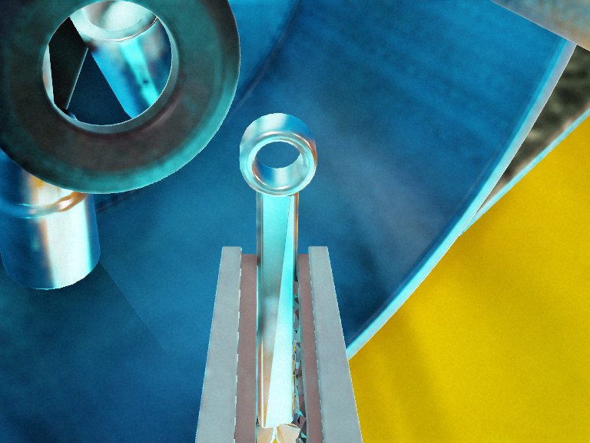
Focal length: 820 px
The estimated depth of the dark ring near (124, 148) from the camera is 18.6 centimetres.
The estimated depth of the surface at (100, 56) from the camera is 19.3 centimetres.
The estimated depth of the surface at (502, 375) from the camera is 30.7 centimetres.
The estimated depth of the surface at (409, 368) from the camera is 31.1 centimetres.
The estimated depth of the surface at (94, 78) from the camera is 24.1 centimetres.
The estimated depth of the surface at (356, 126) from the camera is 28.0 centimetres.
